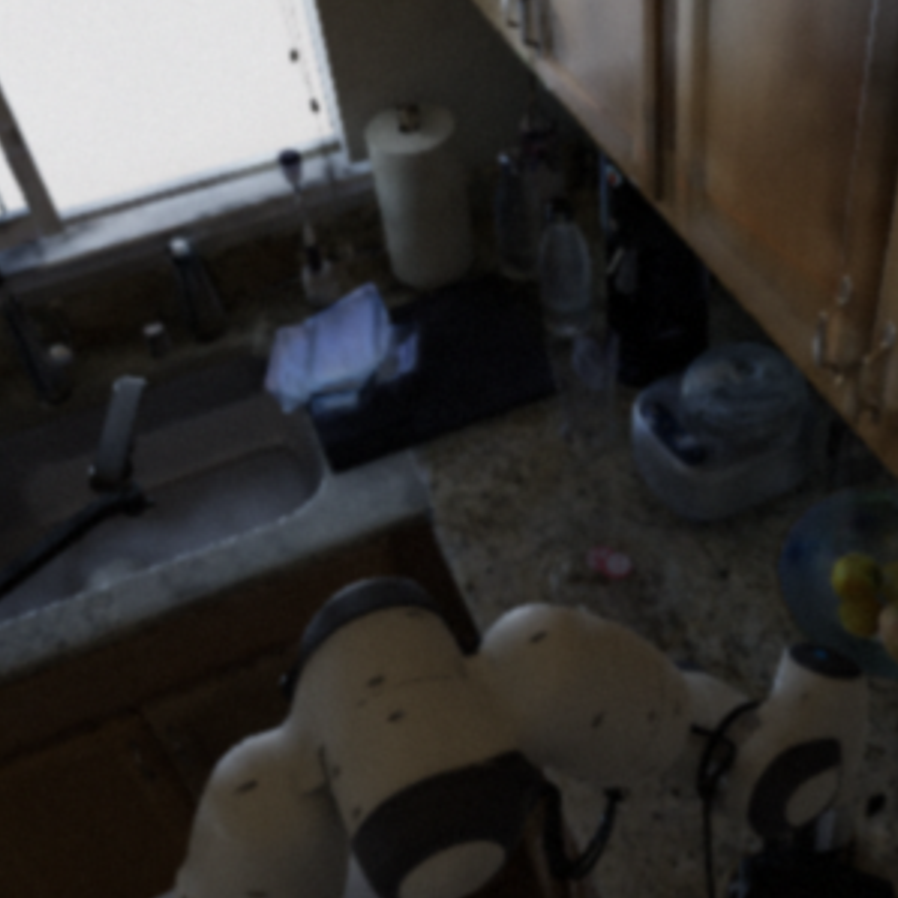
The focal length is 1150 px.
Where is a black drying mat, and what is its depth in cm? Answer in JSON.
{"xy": [494, 343], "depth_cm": 192.2}
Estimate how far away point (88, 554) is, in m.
1.977
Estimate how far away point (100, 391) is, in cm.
193.6
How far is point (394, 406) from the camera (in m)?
1.836
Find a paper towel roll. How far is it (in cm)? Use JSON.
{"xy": [400, 145], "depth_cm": 187.7}
